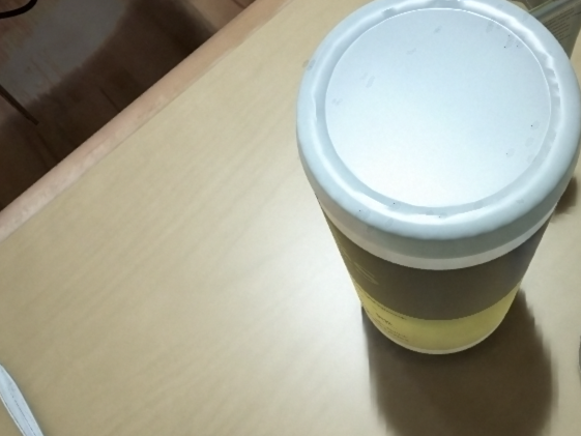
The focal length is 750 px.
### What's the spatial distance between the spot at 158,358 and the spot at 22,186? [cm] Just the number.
102.7

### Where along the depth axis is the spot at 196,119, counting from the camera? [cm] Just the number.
47.3

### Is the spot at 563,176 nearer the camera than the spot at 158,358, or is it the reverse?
spot at 563,176

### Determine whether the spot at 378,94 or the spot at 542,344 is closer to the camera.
spot at 378,94

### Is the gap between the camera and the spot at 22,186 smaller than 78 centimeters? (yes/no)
No

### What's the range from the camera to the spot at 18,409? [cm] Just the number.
43.1

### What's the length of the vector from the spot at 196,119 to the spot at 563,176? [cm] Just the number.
30.4

